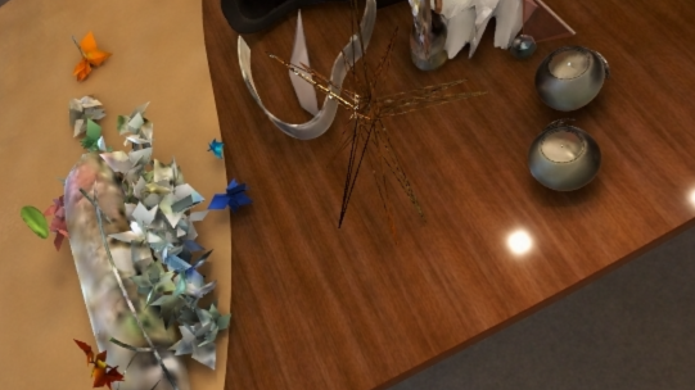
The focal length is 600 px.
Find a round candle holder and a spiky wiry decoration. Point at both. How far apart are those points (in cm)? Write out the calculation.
Round candle holder: pixel (556, 178), depth ≈ 55.4 cm
Spiky wiry decoration: pixel (342, 214), depth ≈ 54.0 cm
Difference in the image plane ≈ 20.3 cm
Depth difference = 55.4 - 54.0 = 1.4 cm
Distance = √(difference in the image plane² + depth difference²) = √(20.3² + 1.4²) = 20.3 cm
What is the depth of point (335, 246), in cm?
66.7
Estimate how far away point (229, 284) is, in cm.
70.1
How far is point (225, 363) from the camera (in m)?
0.663
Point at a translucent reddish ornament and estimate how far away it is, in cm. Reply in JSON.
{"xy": [533, 23], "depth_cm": 63.3}
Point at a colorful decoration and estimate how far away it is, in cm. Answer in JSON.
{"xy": [135, 296], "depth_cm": 67.5}
